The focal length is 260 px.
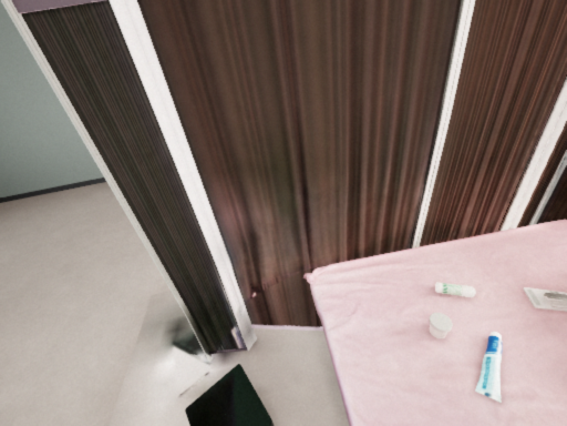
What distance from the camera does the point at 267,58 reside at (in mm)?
728

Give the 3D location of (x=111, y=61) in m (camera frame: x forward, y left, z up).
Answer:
(0.712, 0.481, 0.422)

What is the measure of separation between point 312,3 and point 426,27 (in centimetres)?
29.5

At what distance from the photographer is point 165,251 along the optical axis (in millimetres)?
1081

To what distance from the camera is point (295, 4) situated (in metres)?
0.654

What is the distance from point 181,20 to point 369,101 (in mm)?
575

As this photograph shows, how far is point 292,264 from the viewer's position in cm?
119.0

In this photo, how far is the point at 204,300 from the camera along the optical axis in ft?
4.179

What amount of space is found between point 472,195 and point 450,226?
15.3cm

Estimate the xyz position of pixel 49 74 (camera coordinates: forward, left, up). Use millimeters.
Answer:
(694, 638, 375)

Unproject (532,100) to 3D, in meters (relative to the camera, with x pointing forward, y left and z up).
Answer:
(0.871, -0.849, 0.384)

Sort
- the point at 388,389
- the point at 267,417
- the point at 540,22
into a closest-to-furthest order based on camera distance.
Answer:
the point at 388,389 → the point at 540,22 → the point at 267,417

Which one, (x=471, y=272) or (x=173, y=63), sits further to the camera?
(x=471, y=272)

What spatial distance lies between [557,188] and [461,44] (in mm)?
1117

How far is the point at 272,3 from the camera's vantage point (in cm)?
65.7

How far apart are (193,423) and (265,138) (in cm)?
117.8

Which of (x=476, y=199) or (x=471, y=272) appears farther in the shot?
(x=476, y=199)

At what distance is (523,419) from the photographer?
57.2 cm

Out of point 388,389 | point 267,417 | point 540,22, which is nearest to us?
point 388,389

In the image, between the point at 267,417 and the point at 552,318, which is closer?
the point at 552,318

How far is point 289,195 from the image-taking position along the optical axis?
981mm

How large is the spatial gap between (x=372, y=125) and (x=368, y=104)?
0.216 feet

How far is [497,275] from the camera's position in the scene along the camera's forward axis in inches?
34.85
